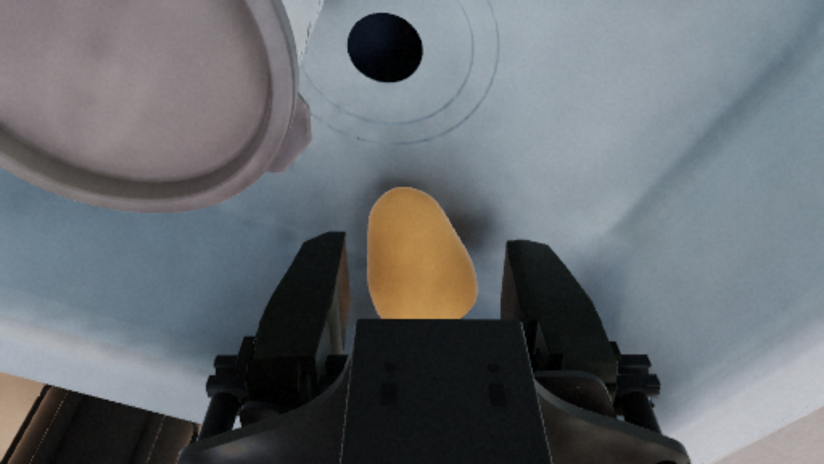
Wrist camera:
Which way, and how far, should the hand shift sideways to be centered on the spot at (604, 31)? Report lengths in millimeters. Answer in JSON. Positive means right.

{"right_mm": 42}

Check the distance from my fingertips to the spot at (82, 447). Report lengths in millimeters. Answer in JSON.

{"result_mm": 232}

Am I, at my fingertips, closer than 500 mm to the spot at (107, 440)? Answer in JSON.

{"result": true}

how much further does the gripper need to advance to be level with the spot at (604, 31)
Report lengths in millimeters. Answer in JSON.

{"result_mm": 6}

